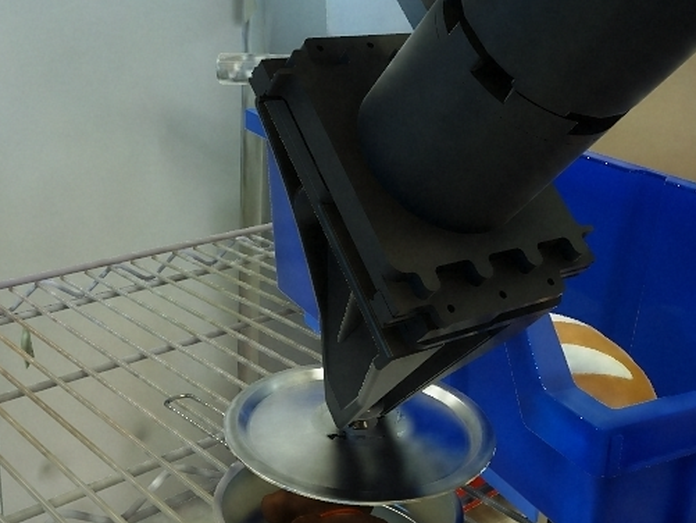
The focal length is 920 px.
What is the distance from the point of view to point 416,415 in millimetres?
349

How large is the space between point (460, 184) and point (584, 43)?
55 mm

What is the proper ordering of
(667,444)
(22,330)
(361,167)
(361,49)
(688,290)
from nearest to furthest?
(361,167) → (361,49) → (667,444) → (688,290) → (22,330)

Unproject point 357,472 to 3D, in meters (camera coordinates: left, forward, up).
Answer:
(-0.003, 0.313, -0.070)

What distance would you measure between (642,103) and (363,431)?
0.53m

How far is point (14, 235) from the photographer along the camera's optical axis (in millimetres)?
1309

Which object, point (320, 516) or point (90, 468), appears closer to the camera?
point (320, 516)

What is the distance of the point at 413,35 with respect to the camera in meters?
0.25

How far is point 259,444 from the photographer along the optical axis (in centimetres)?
32.8

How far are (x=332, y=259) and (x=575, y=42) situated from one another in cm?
12.9

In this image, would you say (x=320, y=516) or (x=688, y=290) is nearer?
(x=320, y=516)

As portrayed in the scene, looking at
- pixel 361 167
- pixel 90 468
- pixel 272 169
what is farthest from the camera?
pixel 90 468

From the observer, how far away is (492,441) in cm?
33.4

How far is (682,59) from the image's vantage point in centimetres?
21.2

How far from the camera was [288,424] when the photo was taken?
33.8 cm

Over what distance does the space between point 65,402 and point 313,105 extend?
1.29m

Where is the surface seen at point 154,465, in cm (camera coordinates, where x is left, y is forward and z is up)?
(9.4, 45.0, -9.9)

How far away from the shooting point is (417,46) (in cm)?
24.0

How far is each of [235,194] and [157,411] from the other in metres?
0.39

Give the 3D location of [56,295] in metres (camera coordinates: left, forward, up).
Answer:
(0.207, 0.646, -0.024)

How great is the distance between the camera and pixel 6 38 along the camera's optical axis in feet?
4.00

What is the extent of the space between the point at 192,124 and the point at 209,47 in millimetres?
124

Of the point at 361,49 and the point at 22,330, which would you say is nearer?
the point at 361,49
